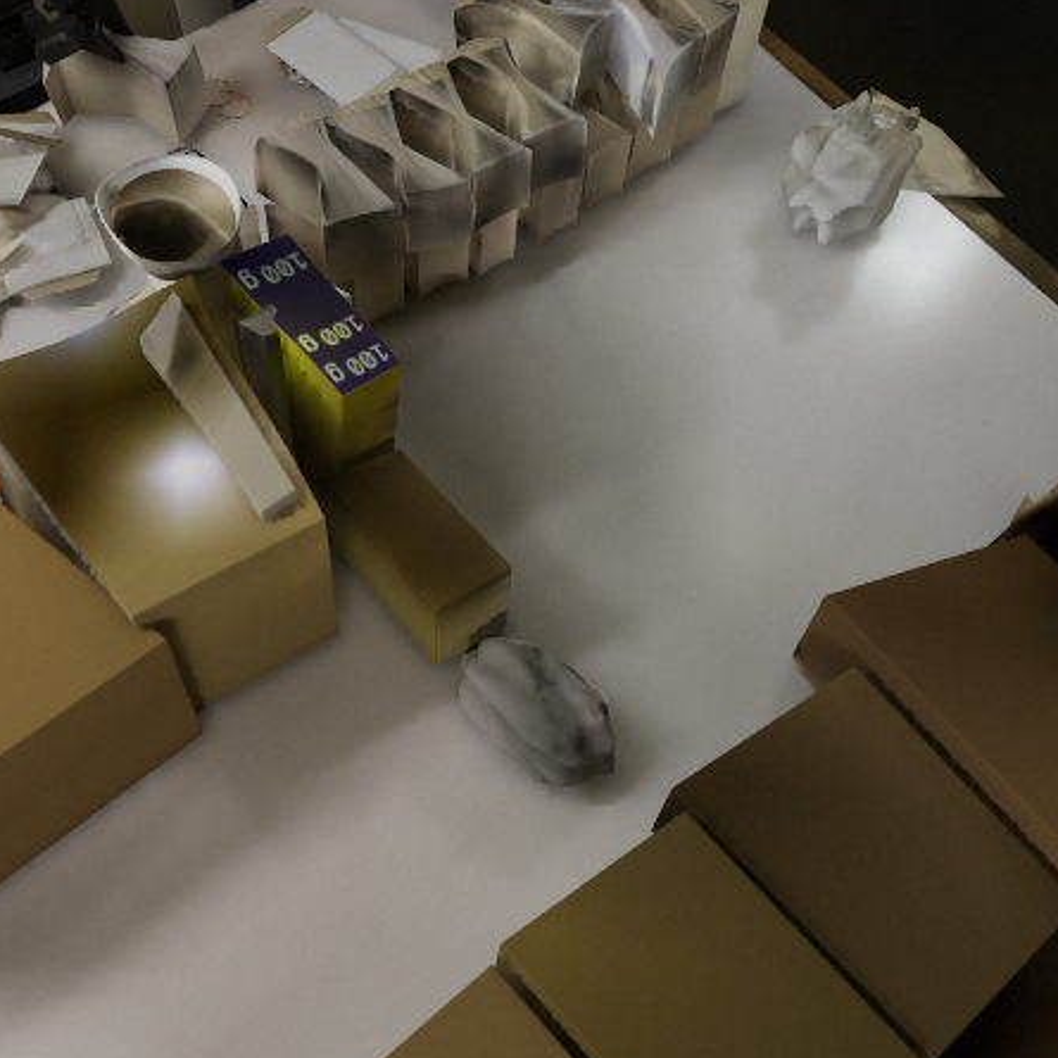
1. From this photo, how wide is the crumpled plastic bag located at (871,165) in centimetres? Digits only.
16
